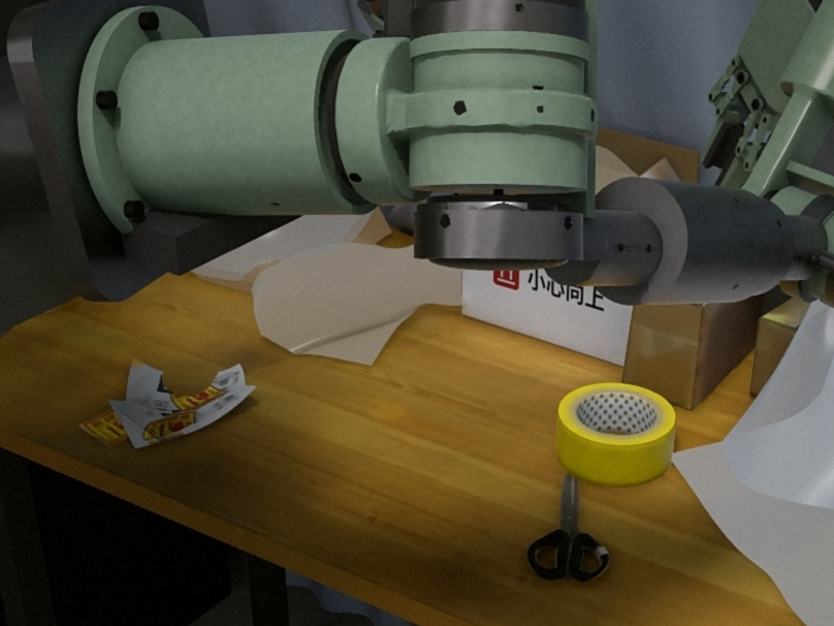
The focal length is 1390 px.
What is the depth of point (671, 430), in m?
1.30
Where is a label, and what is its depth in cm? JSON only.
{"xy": [135, 426], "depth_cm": 135.2}
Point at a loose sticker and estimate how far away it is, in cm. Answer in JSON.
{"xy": [107, 435], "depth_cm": 134.5}
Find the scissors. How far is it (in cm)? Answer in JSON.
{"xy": [579, 538], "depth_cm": 121.6}
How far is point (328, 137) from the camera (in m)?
0.69
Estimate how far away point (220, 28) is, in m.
1.73
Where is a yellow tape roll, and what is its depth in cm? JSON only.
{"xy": [650, 423], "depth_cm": 135.0}
